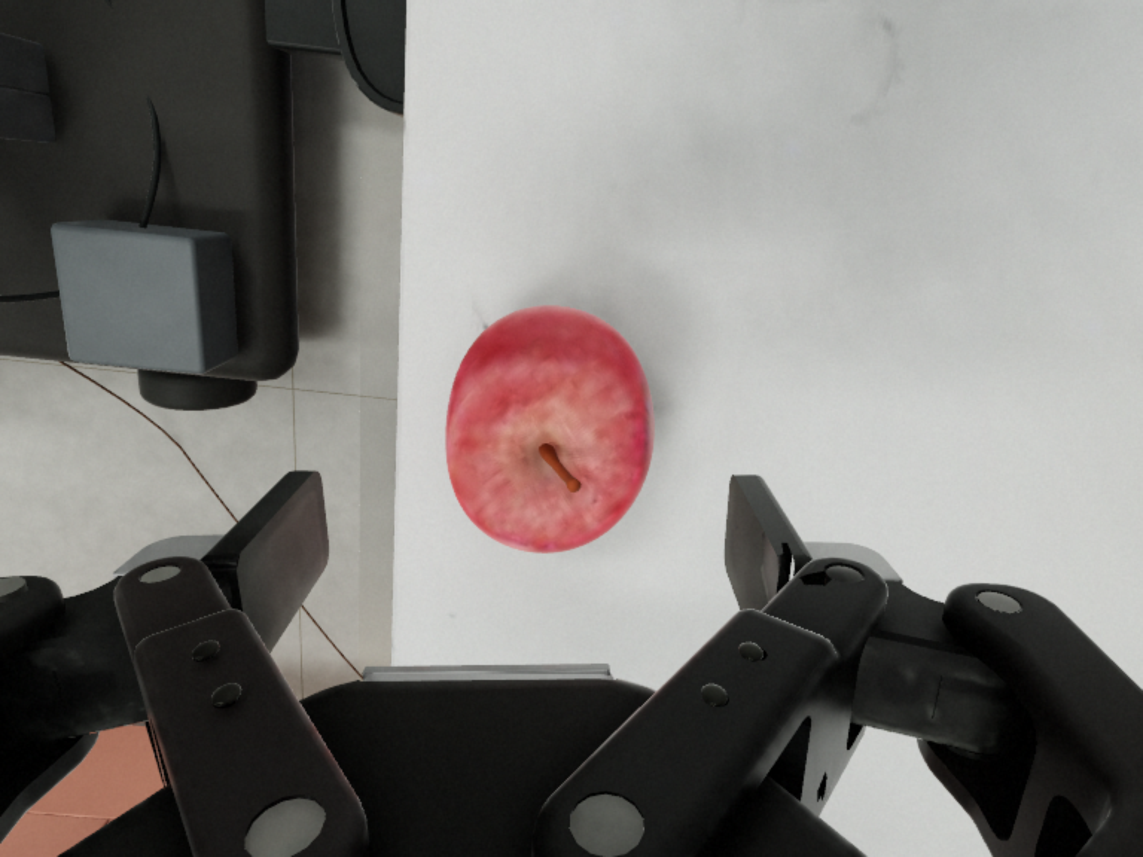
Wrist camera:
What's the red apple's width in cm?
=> 6.2 cm
